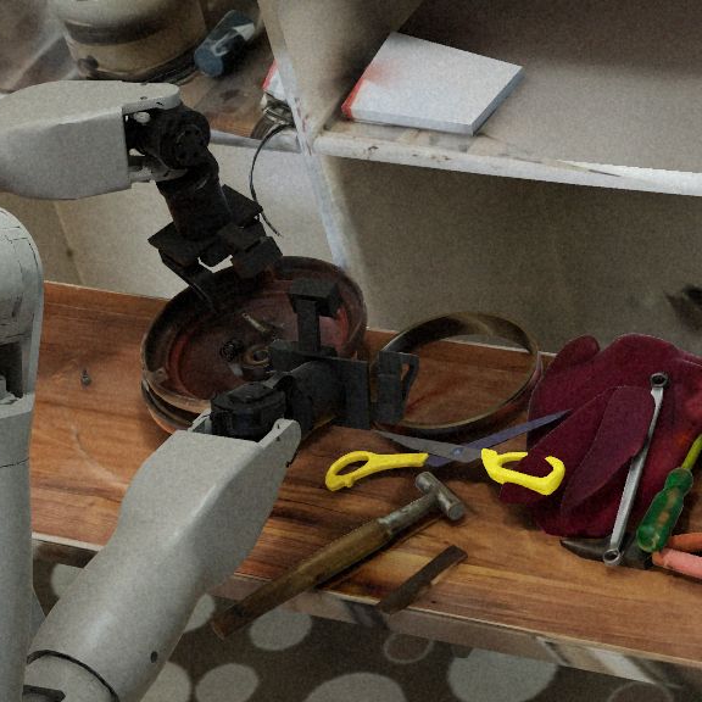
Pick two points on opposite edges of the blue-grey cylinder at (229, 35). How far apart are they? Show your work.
True size ~ 7.8 cm
Edge pixels: (201, 70), (247, 15)
Apparent size = sqrt((247 - 201)**2 + (70 - 15)**2) = 72 px
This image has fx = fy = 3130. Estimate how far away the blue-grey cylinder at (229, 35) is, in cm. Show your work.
Depth = focal length * true size / apparent size = 3130 * 7.8 / 72 = 339.1 cm
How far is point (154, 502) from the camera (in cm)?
268.9
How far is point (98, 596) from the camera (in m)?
2.609
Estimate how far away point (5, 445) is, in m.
2.423
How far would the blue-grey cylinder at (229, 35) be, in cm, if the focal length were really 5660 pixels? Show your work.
Depth = focal length * true size / apparent size = 5660 * 7.8 / 72 = 613.2 cm
